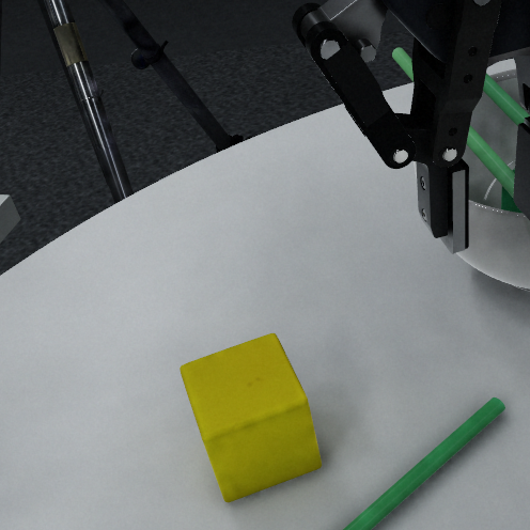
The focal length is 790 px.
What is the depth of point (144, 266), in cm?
52.8
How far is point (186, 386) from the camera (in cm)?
36.8
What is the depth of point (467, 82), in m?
0.26
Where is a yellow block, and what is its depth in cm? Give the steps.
Location: (255, 432)
Opposite edges: (229, 347), (278, 483)
Size in the image = √((278 - 229)² + (483 - 347)²) = 145 px
Actual size ≈ 6.8 cm
Depth = focal length × actual size / size in the image = 790 × 6.8 / 145 = 37.0 cm
